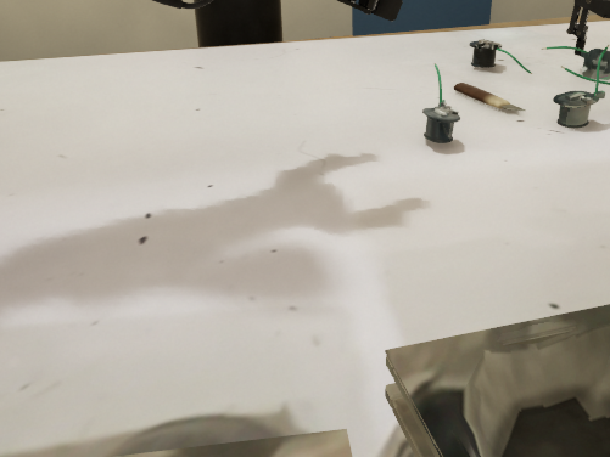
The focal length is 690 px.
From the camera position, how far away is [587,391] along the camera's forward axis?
0.928 ft

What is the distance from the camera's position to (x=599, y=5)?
74.8cm

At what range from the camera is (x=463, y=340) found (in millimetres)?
283

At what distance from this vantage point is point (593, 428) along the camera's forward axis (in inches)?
10.69

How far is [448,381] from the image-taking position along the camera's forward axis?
0.263 metres

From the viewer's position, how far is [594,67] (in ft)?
2.547

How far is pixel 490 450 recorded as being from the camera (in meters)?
0.258

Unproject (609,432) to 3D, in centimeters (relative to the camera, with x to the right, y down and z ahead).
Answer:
(12.2, 8.2, 26.9)

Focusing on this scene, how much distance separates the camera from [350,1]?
0.489 m

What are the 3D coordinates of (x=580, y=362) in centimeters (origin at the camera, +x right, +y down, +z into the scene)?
(11.7, 5.7, 28.5)

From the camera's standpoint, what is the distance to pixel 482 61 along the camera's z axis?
814mm

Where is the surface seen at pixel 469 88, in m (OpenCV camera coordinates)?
(0.178, -0.152, 0.736)
